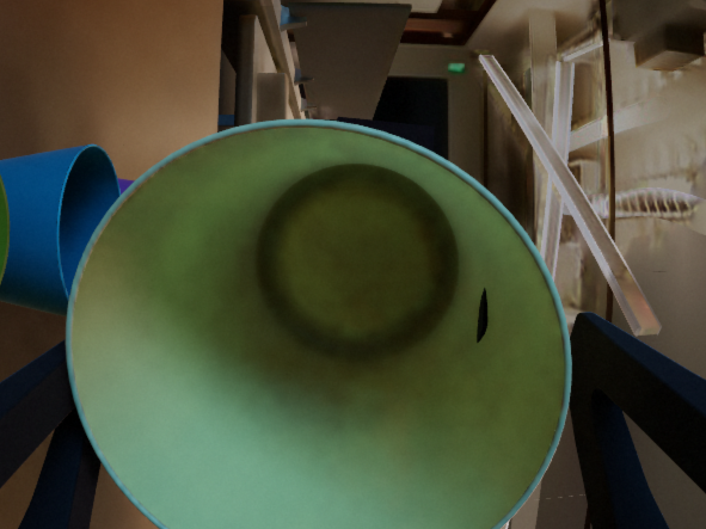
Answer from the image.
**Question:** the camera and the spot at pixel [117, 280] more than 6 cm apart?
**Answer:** yes

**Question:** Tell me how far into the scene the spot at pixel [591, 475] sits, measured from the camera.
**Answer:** 10.2 cm

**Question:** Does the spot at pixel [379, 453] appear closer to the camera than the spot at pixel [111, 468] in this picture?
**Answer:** no

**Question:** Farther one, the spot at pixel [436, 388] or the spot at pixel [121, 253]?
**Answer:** the spot at pixel [436, 388]

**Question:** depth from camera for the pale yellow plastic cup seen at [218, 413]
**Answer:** 13.1 cm

